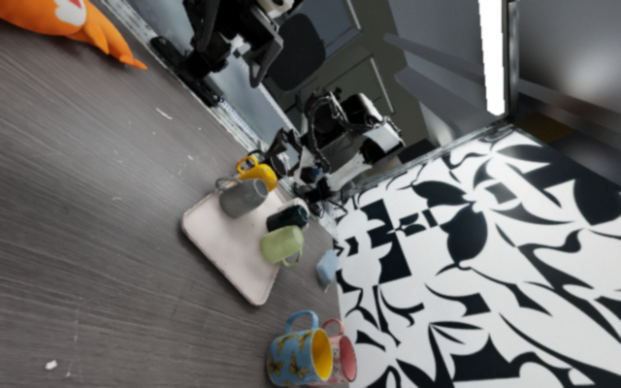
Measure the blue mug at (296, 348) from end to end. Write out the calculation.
Real span ≈ 13.4 cm
Endpoints: (267, 352), (329, 344)
Span in pixels = √((329 - 267)² + (352 - 344)²) = 63 px
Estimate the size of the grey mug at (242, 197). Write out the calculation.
Real span ≈ 11.9 cm
Endpoints: (218, 197), (266, 197)
Span in pixels = 266 - 218 = 48 px
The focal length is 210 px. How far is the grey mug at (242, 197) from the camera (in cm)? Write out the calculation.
Depth = focal length × real span / span in pixels = 210 × 11.9 / 48 = 52.1 cm
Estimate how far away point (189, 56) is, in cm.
56.6
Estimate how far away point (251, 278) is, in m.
0.497
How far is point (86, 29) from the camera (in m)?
0.357
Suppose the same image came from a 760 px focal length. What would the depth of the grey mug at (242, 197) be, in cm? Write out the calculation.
Depth = focal length × real span / span in pixels = 760 × 11.9 / 48 = 188.4 cm
